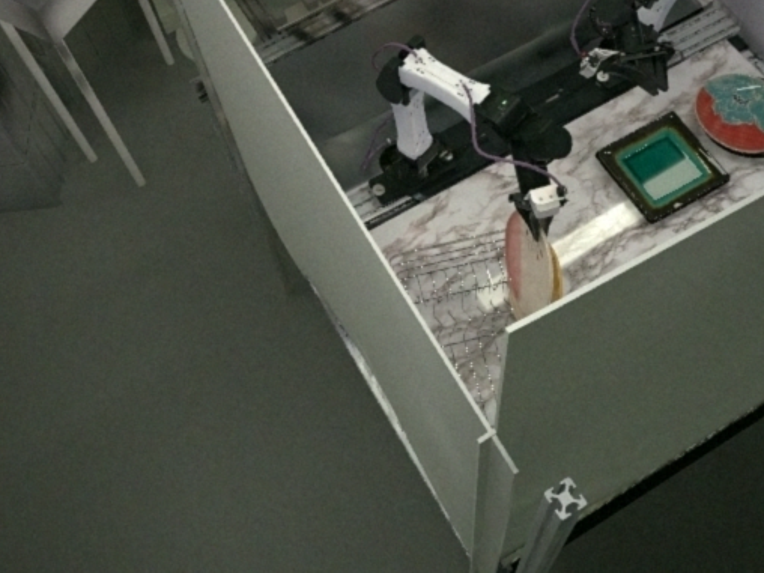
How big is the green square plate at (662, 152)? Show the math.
True size ≈ 20.6 cm
Opposite edges: (636, 130), (691, 199)
Size in pixels = √((691 − 636)² + (199 − 130)²) = 88 px
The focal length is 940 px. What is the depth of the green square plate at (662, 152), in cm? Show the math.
Distance = focal length × true size ÷ size in pixels = 940 × 20.6 ÷ 88 = 220.0 cm
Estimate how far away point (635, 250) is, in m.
2.023
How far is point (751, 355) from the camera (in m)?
1.314
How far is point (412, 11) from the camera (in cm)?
239.4
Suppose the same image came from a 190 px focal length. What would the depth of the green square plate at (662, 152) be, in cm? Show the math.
Distance = focal length × true size ÷ size in pixels = 190 × 20.6 ÷ 88 = 44.5 cm
